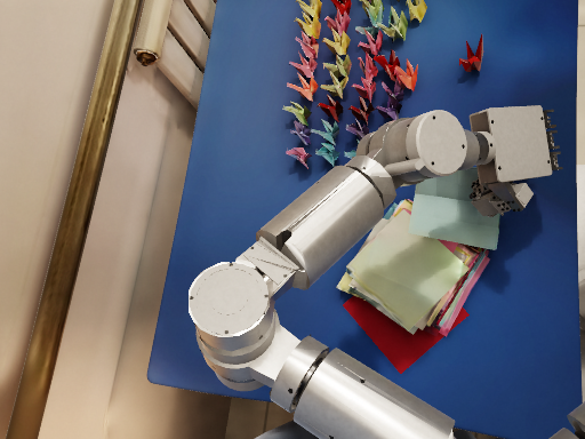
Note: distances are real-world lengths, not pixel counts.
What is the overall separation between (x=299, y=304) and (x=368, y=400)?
471 mm

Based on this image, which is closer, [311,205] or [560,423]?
[311,205]

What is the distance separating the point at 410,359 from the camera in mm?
855

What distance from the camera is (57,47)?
2.616 feet

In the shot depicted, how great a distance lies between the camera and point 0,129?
710 mm

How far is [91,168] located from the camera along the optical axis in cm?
80.0

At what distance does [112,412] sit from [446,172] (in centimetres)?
82.0

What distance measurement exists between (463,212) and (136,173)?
0.606 meters

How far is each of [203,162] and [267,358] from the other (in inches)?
23.75

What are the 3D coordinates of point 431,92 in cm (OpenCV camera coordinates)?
(24.9, -22.9, 96.1)

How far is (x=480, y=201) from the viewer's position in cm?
73.0

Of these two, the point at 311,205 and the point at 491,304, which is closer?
the point at 311,205

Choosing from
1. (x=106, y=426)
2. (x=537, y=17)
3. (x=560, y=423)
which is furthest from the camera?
(x=106, y=426)

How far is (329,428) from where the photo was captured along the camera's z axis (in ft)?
1.501

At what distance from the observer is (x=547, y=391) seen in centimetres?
79.9

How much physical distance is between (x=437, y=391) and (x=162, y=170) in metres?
0.687

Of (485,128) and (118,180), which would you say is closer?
(485,128)

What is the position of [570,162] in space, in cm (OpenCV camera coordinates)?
(45.4, -9.2, 87.3)

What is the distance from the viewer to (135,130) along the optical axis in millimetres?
1015

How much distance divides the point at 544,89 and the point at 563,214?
22.1 centimetres

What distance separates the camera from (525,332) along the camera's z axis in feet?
2.713

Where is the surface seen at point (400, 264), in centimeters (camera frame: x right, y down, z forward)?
(17.3, 7.2, 85.7)

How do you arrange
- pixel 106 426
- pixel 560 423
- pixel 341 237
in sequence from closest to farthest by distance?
pixel 341 237 → pixel 560 423 → pixel 106 426
